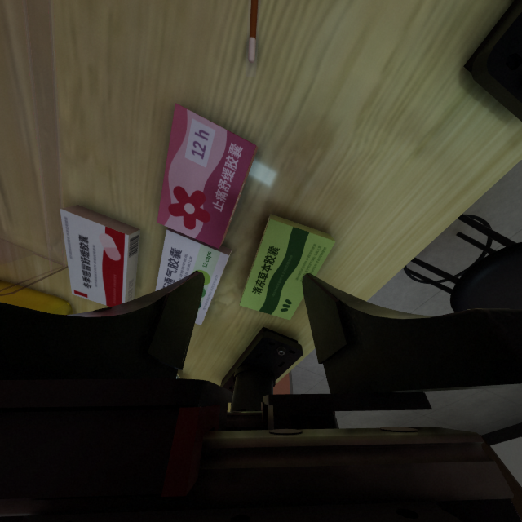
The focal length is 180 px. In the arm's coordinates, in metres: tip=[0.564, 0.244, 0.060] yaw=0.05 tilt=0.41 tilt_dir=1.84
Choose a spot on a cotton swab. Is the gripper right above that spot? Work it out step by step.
Cotton swab: at (251, 27)
Where the gripper would land: (259, 238)
Error right in the image ~ -0.010 m
Error up in the image ~ 0.161 m
Image right, in the arm's axes = (cos(yaw), sin(yaw)) = (cos(0.05), sin(0.05)) = (0.999, 0.050)
Image up, in the arm's axes = (-sin(yaw), cos(yaw)) = (-0.050, 0.999)
Move = error right * image right + error up * image up = -0.010 * (0.999, 0.050) + 0.161 * (-0.050, 0.999) = (-0.018, 0.160) m
New position = tip + move = (0.564, 0.244) + (-0.018, 0.160) = (0.546, 0.404) m
Distance to move = sqrt((-0.018)**2 + 0.160**2) = 0.161 m
Lined up (within 0.02 m)? 0.161 >= 0.02, so no
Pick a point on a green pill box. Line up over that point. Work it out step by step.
Green pill box: at (287, 267)
Where the gripper would land: (259, 238)
Error right in the image ~ 0.034 m
Error up in the image ~ -0.025 m
Image right, in the arm's axes = (cos(yaw), sin(yaw)) = (cos(0.05), sin(0.05)) = (0.999, 0.050)
Image up, in the arm's axes = (-sin(yaw), cos(yaw)) = (-0.050, 0.999)
Move = error right * image right + error up * image up = 0.034 * (0.999, 0.050) + (-0.025) * (-0.050, 0.999) = (0.035, -0.023) m
New position = tip + move = (0.564, 0.244) + (0.035, -0.023) = (0.599, 0.221) m
Distance to move = sqrt(0.035**2 + (-0.023)**2) = 0.042 m
Lined up before moving (within 0.02 m)? 0.042 >= 0.02, so no
